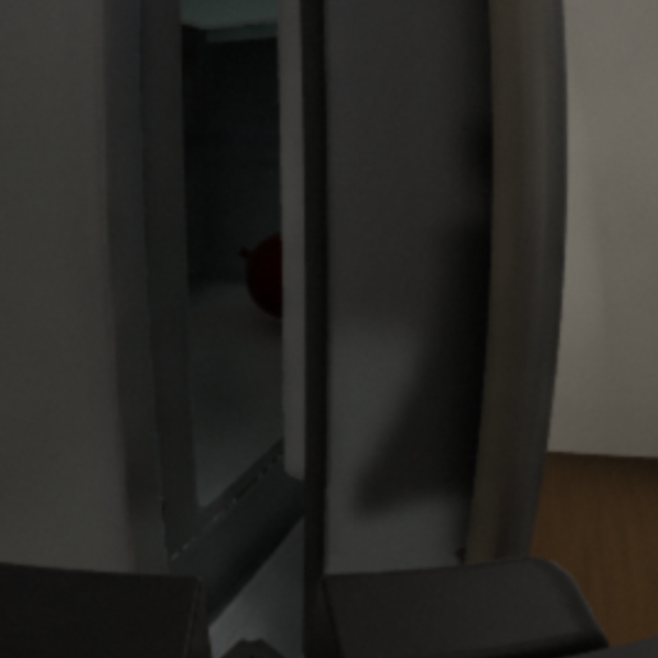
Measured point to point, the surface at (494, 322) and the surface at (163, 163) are twelve centimetres apart.
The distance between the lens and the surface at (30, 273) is nineteen centimetres.
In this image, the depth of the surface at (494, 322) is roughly fourteen centimetres.
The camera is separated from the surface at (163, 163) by twenty centimetres.
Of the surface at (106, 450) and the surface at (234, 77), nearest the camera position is the surface at (106, 450).
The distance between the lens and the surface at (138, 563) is twenty-one centimetres.
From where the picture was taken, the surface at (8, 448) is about twenty-one centimetres away.
